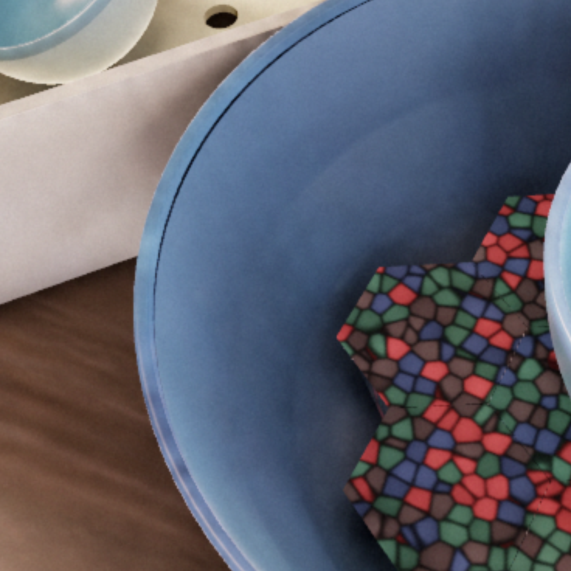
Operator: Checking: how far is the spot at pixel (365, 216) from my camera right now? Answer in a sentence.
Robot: I'd say 29.5 cm.
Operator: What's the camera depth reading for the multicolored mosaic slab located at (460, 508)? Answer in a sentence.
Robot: Its depth is about 25.5 cm.
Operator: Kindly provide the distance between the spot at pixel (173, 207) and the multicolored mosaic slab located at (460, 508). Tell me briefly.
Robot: About 8.2 cm.
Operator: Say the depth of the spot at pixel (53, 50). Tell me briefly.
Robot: Around 30.9 cm.
